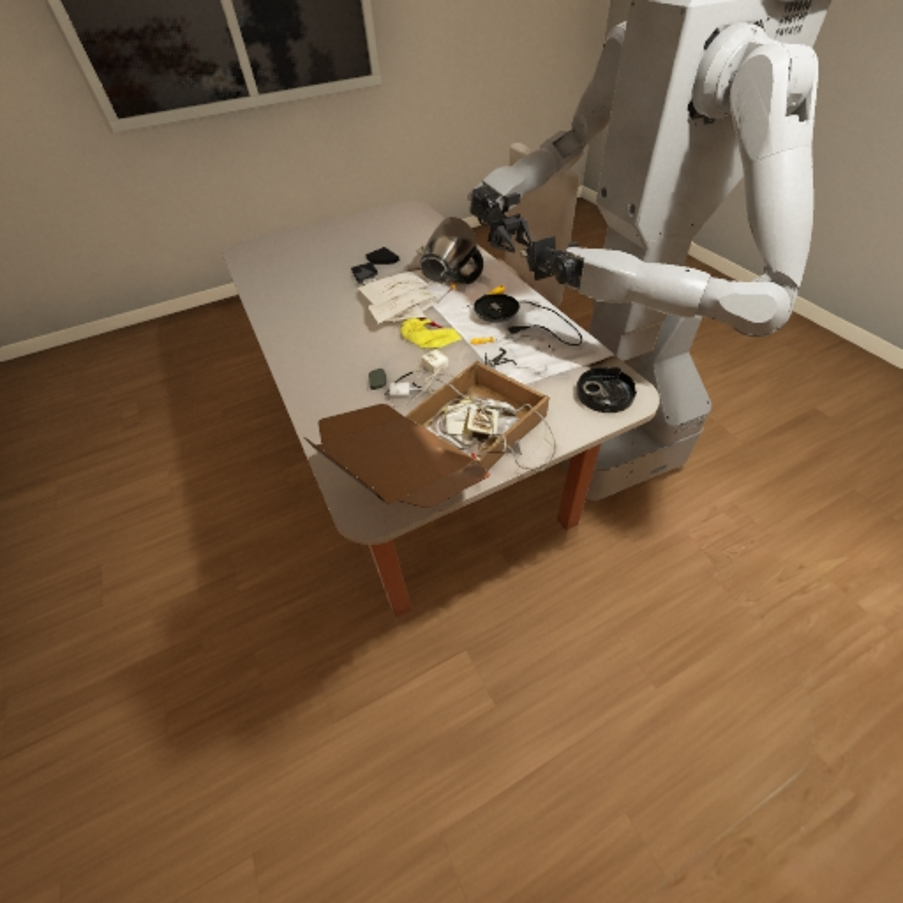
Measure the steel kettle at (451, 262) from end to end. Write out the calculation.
Physical span ≈ 21.9 cm
Endpoints: (439, 225), (458, 283)
Span in the image = √((458 - 439)² + (283 - 225)²) = 61 px
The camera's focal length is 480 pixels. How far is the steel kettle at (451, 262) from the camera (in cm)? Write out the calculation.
Depth = focal length · physical span / span in the image = 480 · 21.9 / 61 = 172.3 cm
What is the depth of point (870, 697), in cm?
141.4
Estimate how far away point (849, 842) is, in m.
1.205
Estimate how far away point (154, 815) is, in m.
1.309
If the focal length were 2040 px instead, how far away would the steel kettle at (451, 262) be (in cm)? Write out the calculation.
Depth = focal length · physical span / span in the image = 2040 · 21.9 / 61 = 732.4 cm
